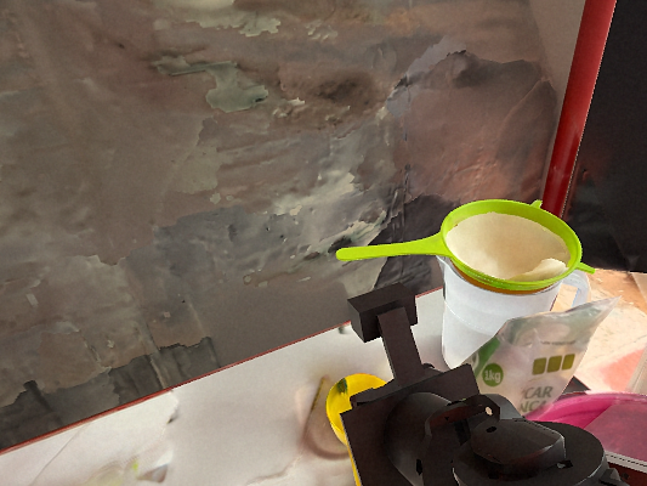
shallower of the spot at (408, 367) and the green strainer @ (515, 256):
The spot at (408, 367).
the pink plastic basin @ (572, 405) distance to camera:
424 mm.
the spot at (488, 286) z-depth:
457 mm.
